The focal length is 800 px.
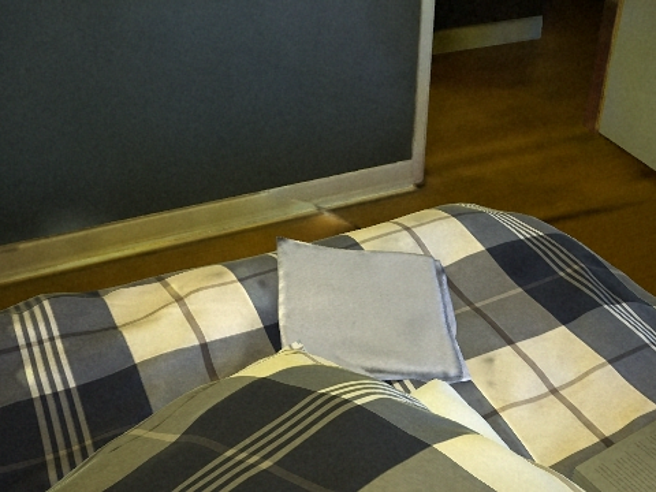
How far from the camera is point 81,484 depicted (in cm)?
50.7

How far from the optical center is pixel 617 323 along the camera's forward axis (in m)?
0.90

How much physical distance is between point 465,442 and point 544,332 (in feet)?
1.47

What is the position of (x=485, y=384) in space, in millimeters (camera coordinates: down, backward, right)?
(145, -824, 165)

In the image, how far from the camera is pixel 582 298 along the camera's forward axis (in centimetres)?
93.7

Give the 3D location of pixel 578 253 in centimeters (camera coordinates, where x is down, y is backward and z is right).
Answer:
(1.0, -102.9, 32.9)

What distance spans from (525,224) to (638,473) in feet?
1.42

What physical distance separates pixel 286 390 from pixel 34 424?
1.141 ft

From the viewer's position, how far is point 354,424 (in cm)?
48.0

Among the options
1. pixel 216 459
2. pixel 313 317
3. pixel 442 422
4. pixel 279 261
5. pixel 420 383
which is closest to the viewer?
pixel 216 459

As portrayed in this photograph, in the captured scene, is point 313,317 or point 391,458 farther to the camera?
point 313,317

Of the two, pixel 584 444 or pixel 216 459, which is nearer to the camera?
pixel 216 459

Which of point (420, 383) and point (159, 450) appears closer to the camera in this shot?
point (159, 450)

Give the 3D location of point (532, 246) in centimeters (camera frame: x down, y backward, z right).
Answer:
(0.1, -102.4, 26.6)

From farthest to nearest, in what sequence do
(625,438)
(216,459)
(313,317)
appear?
(313,317) → (625,438) → (216,459)

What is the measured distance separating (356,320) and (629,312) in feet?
1.08

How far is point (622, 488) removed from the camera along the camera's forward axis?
701mm

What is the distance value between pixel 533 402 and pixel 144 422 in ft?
1.35

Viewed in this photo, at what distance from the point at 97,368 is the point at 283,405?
1.193 feet

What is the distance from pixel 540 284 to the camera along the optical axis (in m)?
0.97

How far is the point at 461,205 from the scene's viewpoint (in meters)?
1.13

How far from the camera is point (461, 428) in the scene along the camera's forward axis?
511 mm

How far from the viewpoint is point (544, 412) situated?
80.0cm
